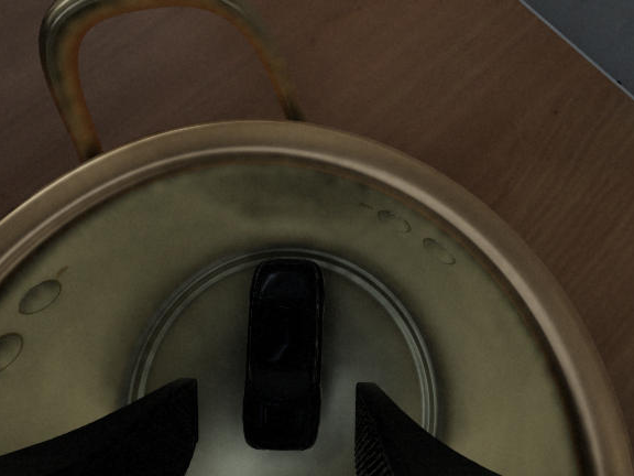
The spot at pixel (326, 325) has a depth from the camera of 14.6 cm.
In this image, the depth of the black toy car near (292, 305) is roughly 12.3 cm.
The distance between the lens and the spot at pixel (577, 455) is 7.8 cm.
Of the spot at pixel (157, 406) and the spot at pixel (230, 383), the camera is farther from the spot at pixel (230, 383).
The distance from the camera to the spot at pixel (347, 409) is 14.0 cm.
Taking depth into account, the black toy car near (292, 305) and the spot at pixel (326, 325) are 2.9 cm apart.
